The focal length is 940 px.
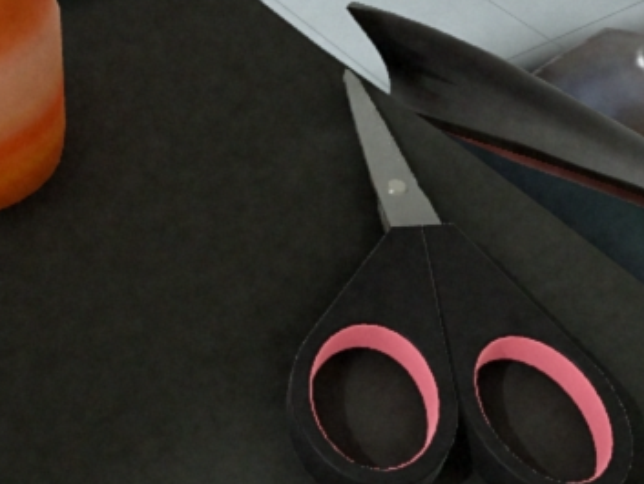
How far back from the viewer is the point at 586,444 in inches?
7.07

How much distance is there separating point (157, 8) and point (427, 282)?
0.391 ft

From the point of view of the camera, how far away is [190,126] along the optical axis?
0.224m

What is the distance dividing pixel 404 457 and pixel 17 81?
10.1cm

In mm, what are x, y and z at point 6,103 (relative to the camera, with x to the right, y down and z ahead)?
(-62, -27, 178)

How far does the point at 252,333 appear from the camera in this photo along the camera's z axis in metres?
0.184

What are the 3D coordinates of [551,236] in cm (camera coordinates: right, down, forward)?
(5.1, -0.1, 21.8)

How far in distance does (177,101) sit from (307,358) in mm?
87

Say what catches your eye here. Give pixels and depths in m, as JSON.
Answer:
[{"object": "black handled scissors", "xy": [446, 293], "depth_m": 0.189}]

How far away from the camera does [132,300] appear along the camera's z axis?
0.604 feet

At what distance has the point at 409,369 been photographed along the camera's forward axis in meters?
0.182

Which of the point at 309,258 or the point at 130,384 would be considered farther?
the point at 309,258

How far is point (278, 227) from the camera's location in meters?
0.205

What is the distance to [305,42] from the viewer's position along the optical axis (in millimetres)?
256

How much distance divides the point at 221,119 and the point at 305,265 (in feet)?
0.164

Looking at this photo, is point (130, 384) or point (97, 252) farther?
point (97, 252)

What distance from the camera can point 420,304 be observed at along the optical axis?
18.5 centimetres
